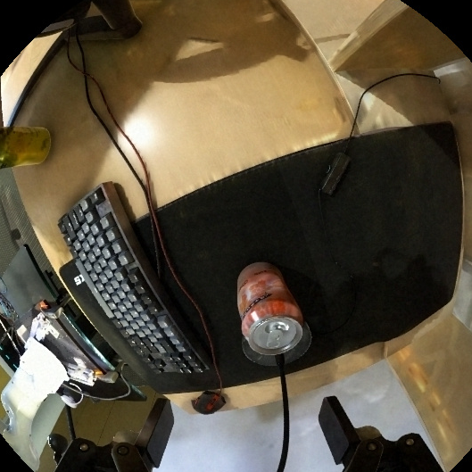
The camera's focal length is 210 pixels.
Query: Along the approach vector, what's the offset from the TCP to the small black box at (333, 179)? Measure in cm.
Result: Close to 13.3 cm.
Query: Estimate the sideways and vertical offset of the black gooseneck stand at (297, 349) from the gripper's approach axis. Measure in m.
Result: It's 0.095 m right and 0.094 m down.
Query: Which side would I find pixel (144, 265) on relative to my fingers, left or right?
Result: It's left for pixel (144, 265).
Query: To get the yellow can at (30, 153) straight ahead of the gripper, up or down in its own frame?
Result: The gripper should go up.
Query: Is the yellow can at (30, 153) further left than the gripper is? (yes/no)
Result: yes
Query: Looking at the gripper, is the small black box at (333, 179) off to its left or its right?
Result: Right, I think.
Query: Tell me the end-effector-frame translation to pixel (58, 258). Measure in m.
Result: Shift 0.361 m left, 0.068 m up and 0.194 m forward.
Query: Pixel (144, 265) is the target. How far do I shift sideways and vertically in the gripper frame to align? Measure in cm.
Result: Shift 14.2 cm left and 6.1 cm up.
